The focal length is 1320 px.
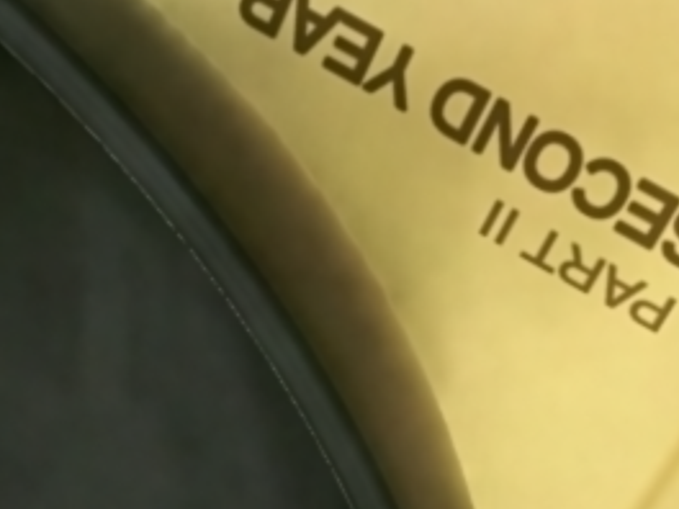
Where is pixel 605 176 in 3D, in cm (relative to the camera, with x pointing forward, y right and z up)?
(14.0, 2.8, 0.8)

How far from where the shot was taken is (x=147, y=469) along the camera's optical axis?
156mm

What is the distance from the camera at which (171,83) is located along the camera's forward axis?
0.277 feet

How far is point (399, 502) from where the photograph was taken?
0.257 feet

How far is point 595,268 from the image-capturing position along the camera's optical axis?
0.143 metres

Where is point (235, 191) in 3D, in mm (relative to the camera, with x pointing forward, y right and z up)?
(80, -6, 4)

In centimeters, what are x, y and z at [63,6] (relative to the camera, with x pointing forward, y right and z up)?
(8.0, -1.6, 1.5)

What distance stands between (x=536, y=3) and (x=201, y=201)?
72 millimetres

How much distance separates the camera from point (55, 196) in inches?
5.82

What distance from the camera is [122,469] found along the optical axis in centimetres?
15.7

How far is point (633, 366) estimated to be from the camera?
5.70 inches

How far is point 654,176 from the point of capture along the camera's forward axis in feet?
0.455

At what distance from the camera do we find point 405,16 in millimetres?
141
